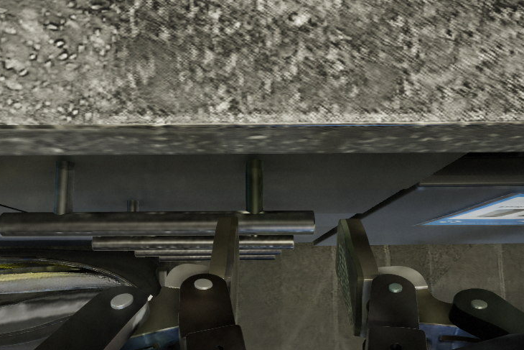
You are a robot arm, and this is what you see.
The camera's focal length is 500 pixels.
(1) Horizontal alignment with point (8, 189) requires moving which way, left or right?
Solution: Left!
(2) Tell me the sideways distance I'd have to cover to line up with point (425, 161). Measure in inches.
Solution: Approximately 2.9 inches to the right.
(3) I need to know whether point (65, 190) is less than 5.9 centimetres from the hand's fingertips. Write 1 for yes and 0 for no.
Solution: 0
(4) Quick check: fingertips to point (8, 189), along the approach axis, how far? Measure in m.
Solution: 0.144 metres from the fingertips.
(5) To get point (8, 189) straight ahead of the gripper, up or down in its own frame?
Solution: Shift down.
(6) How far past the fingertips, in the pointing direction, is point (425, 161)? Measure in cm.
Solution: Still 8.5 centimetres.
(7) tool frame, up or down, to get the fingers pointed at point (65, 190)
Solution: It's down in the gripper's frame.
